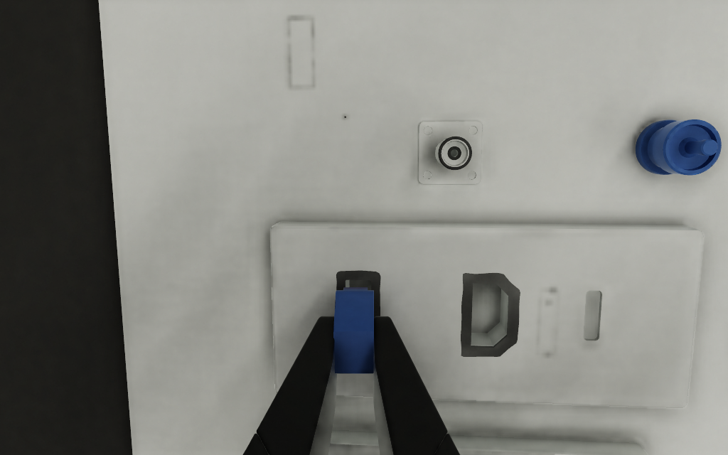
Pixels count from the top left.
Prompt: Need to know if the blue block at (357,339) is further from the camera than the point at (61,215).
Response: nope

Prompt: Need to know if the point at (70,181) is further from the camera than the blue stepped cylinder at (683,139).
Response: yep

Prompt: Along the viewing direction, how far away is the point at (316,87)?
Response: ~145 millimetres

